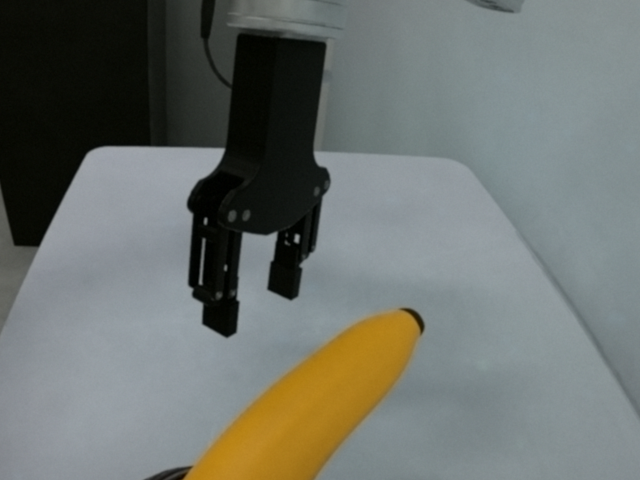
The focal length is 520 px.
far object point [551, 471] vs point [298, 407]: Point [551, 471].
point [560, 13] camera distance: 54.8 centimetres.
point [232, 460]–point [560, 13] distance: 61.1 centimetres.
